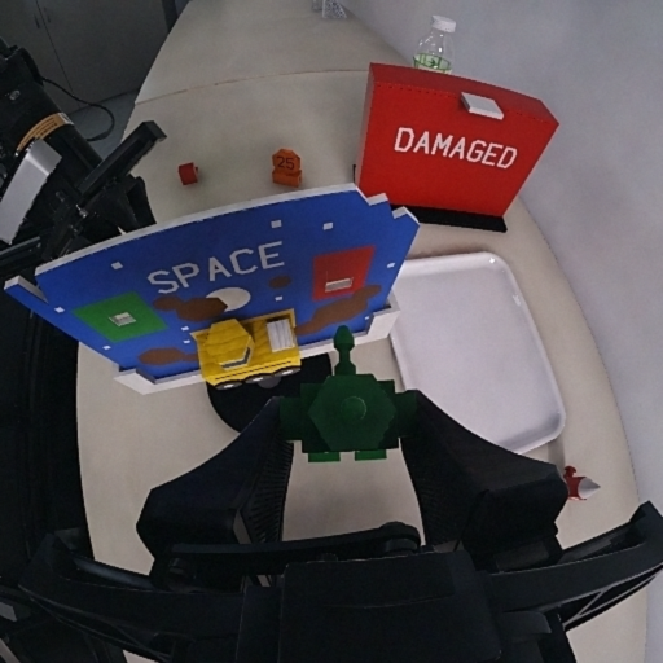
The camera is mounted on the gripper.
| Euclidean the toy rocket at (583, 488)–the spot at (146, 341) | 16 inches. |
| the spot at (307, 166) camera range | 19 inches. |
| farthest of the clear bottle at (435, 56) and the toy rocket at (583, 488) | The clear bottle. |
| depth of the orange sign at (280, 159) | 17 inches. |
| which farther the moon buggy at (257, 347) or the upright panel at (143, 280) | The moon buggy. |
| less depth (the spot at (629, 268) vs the spot at (277, 71)) | The spot at (629, 268). |
